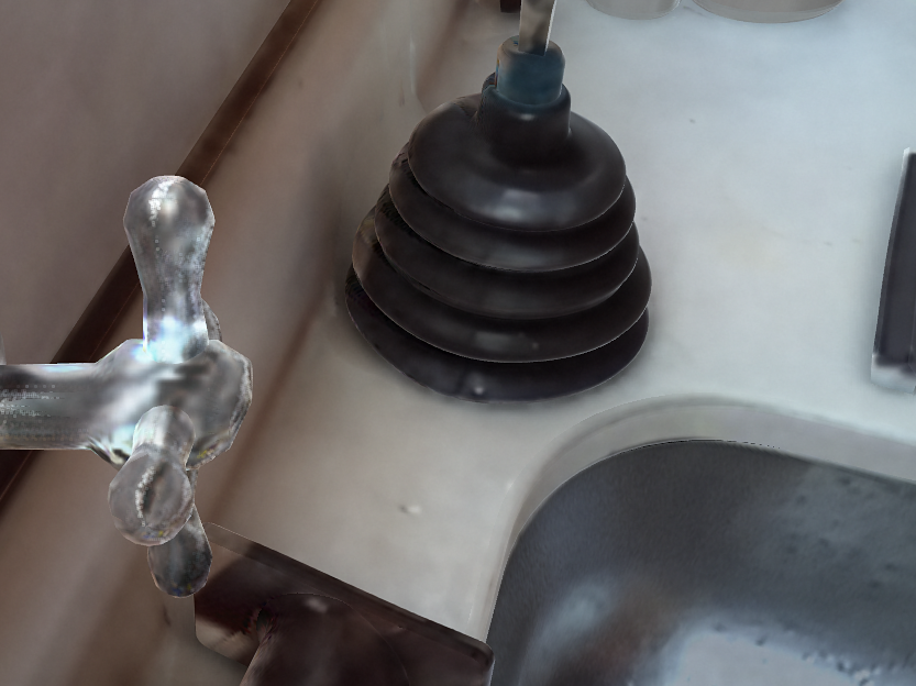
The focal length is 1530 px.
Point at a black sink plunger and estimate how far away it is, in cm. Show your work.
Pixel: (509, 207)
Endpoints: (352, 254), (624, 163)
Apparent size = sqrt((624 - 352)**2 + (254 - 163)**2) = 287 px
Real size ~ 9.6 cm
Distance = focal length * real size / apparent size = 1530 * 9.6 / 287 = 51.2 cm
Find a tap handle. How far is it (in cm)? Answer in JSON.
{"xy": [176, 422], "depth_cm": 19.2}
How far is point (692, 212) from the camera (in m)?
0.59
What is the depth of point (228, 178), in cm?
45.5
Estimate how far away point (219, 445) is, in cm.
19.9
